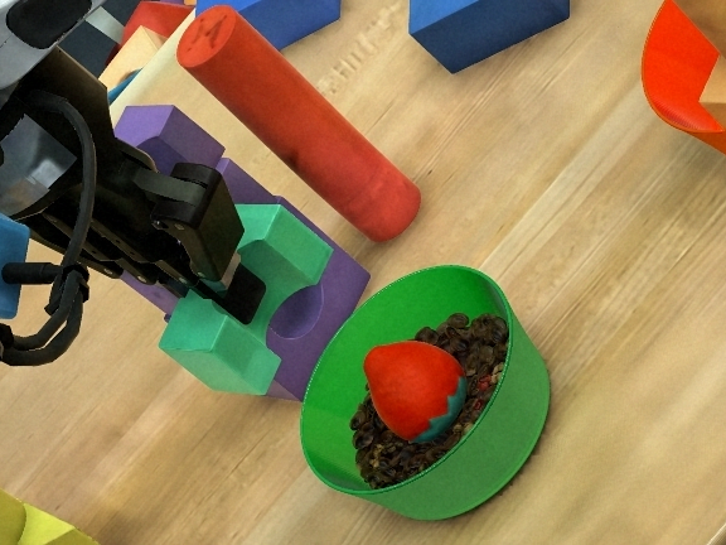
Operator: ok so the small green block located at x=251, y=371 and the spot at pixel x=179, y=498, which one is further away from the camera in this shot
A) the small green block located at x=251, y=371 B) the spot at pixel x=179, y=498
Robot: B
Operator: Looking at this photo, what's the depth of the spot at pixel x=262, y=64?
A) 1.31 m B) 0.81 m
Robot: A
Operator: From the green bowl located at x=524, y=419, how far is the red cylinder block located at x=275, y=97?
A) 0.31 m B) 0.21 m
Robot: B
Operator: Find the distance between the spot at pixel x=688, y=172 and the small green block located at x=251, y=371.
A) 0.16 m B) 0.23 m
Robot: B
Operator: Checking: how far is the spot at pixel x=701, y=230 from the spot at pixel x=284, y=430?
A) 0.13 m B) 0.24 m
Robot: B
Operator: The red cylinder block located at x=275, y=97 is how far from the camera?
A) 1.32 m B) 0.39 m C) 0.58 m D) 0.87 m
Robot: A
Operator: How far back from the lens is the green bowl located at x=524, y=419?
A) 1.83 m B) 2.72 m C) 4.05 m D) 1.23 m
Robot: D
